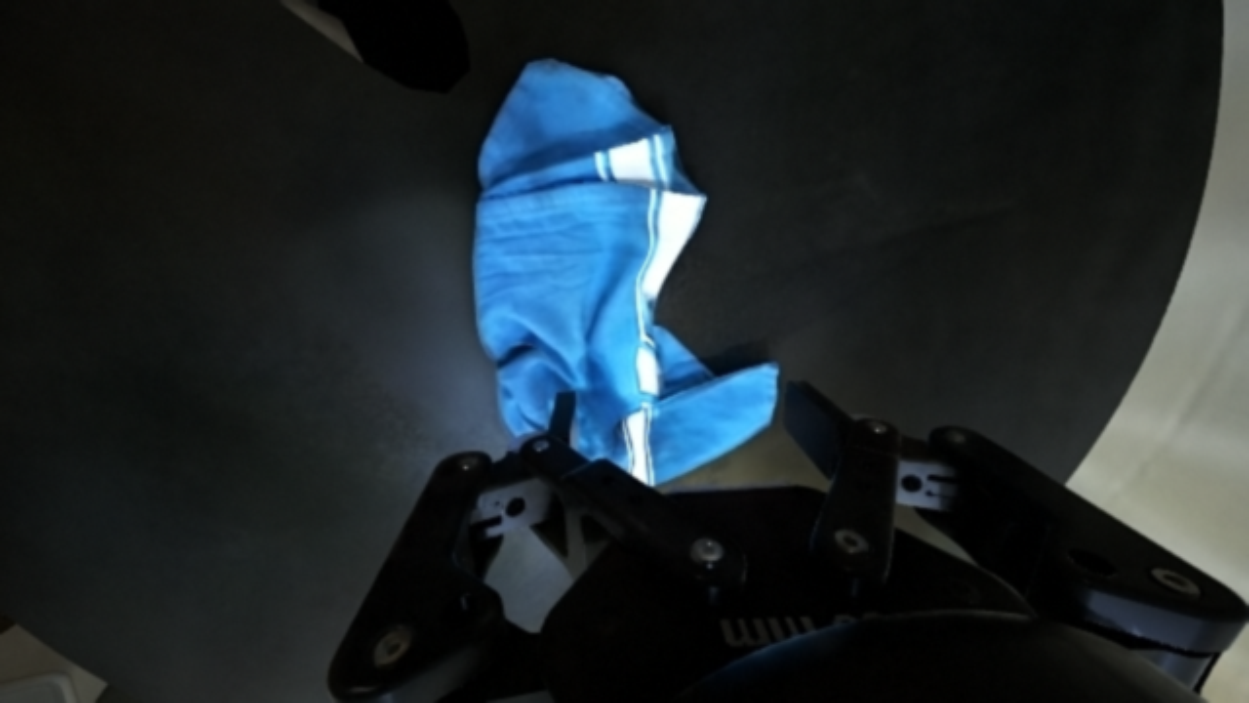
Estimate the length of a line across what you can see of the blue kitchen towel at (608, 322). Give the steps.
Actual span ≈ 30.0 cm
Edges: (510, 92), (675, 476)
Span in pixels = √((675 - 510)² + (476 - 92)²) = 418 px
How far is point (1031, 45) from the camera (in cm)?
27.4
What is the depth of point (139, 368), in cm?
24.7
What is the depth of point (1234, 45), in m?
0.47
